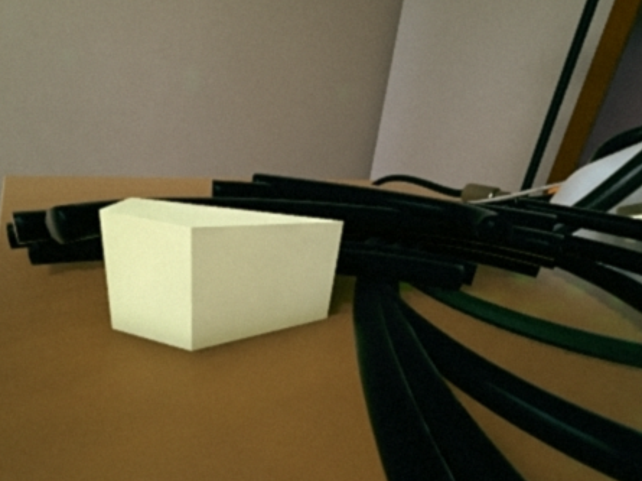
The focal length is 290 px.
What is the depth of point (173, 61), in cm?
113.0
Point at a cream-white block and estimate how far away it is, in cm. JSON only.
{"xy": [205, 273], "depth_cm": 7.3}
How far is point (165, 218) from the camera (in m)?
0.07
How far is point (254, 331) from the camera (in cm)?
8.8
